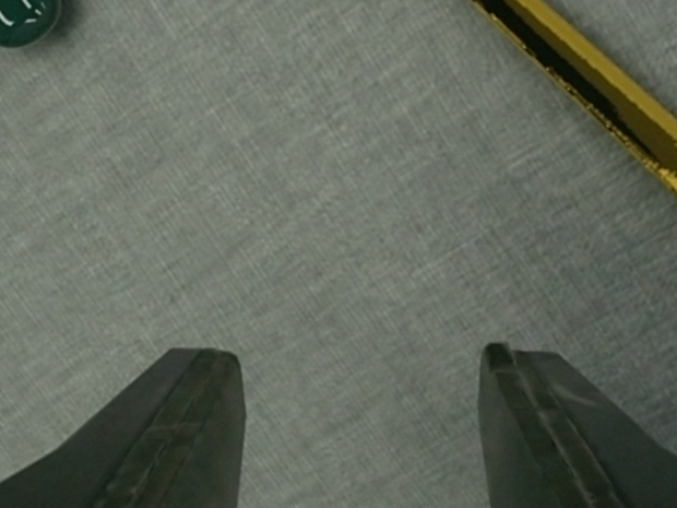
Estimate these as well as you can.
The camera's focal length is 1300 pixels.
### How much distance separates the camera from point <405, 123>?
Approx. 22.6cm

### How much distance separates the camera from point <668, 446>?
Approx. 23.7cm

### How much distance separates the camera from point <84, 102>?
Approx. 23.0cm

